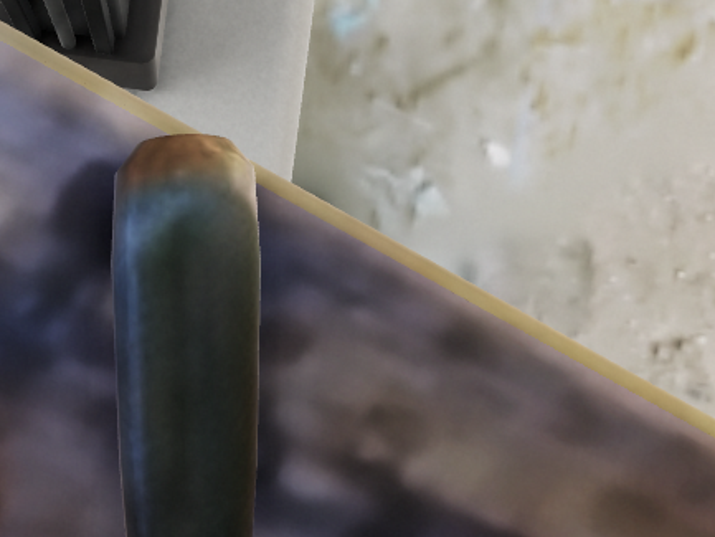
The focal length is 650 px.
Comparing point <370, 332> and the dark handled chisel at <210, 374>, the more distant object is point <370, 332>.
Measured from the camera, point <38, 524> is 11.9 cm away.
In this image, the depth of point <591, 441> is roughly 15.3 cm.
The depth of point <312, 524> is 13.5 cm.
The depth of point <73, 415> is 12.3 cm.
